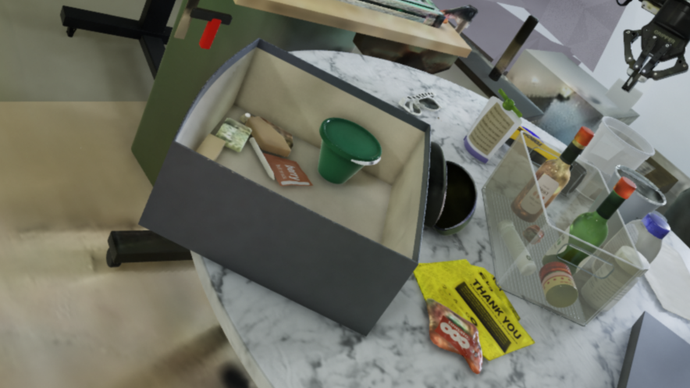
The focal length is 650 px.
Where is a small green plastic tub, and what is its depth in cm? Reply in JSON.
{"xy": [357, 152], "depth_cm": 86.2}
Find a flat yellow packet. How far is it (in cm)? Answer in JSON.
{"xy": [487, 311], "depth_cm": 82.9}
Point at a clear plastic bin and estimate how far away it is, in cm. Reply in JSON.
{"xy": [615, 262], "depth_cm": 84.6}
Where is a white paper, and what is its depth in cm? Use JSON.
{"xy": [674, 285], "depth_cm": 114.4}
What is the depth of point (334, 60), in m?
1.236
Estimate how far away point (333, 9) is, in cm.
128.3
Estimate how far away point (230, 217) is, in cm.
65.2
